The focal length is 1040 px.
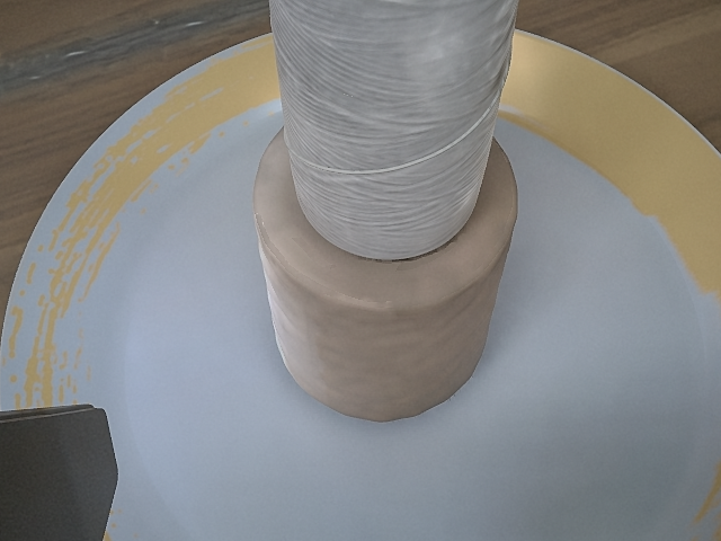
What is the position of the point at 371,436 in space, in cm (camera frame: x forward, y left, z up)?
(33.6, -0.3, -5.4)

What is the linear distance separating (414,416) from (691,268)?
0.11 meters

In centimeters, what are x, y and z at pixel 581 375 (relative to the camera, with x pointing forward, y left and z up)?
(34.6, -7.4, -3.5)

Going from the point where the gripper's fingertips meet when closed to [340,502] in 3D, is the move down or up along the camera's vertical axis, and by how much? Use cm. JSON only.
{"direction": "down", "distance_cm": 5.3}

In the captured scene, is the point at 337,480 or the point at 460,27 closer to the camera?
the point at 460,27

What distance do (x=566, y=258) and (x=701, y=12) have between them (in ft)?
0.43

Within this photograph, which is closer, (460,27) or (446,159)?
(460,27)

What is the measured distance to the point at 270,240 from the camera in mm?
272

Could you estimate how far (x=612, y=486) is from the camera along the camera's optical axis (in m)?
0.33

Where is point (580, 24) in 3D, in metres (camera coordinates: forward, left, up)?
(0.419, -0.089, 0.099)

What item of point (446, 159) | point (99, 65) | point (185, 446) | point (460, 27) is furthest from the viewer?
point (99, 65)

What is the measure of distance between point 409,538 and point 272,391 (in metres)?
0.07

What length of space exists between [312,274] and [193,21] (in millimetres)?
192

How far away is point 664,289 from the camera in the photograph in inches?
14.20

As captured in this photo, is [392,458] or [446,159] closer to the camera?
[446,159]

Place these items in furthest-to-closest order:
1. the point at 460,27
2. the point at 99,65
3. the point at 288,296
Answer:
the point at 99,65 → the point at 288,296 → the point at 460,27

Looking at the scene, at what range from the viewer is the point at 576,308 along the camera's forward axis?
35.7 cm

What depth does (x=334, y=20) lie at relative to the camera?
0.623 ft

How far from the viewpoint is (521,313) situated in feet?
1.17

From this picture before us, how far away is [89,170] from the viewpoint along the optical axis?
36.9cm

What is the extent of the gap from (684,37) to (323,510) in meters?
0.24

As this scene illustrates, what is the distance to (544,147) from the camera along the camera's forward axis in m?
0.39

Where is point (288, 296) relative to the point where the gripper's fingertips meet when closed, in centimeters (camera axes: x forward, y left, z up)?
(16.1, 2.8, 1.2)

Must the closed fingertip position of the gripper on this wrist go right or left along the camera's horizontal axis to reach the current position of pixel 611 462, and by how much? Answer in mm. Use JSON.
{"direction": "right", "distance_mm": 72}

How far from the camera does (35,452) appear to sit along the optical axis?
9.5cm

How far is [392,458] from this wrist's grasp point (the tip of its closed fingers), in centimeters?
21.4

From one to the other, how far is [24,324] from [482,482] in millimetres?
157
